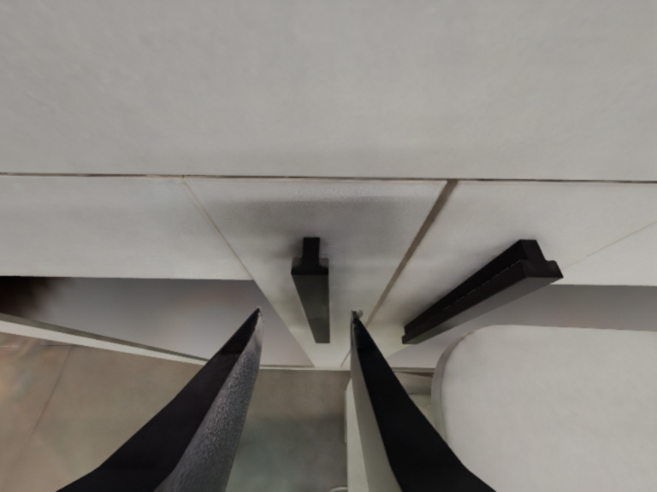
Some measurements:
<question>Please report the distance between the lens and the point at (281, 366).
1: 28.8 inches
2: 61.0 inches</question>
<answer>1</answer>
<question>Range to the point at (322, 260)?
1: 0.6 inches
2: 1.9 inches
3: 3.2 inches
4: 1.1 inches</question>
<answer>3</answer>
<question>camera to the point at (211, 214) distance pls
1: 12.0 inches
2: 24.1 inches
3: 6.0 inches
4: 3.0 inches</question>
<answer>4</answer>
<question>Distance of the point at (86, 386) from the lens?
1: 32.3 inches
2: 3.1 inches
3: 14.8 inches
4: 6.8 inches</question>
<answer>1</answer>
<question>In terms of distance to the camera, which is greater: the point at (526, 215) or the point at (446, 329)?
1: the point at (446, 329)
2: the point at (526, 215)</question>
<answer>1</answer>
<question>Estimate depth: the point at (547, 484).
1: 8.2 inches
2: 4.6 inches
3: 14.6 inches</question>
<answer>2</answer>
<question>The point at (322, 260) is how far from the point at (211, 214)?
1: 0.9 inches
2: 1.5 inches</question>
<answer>2</answer>
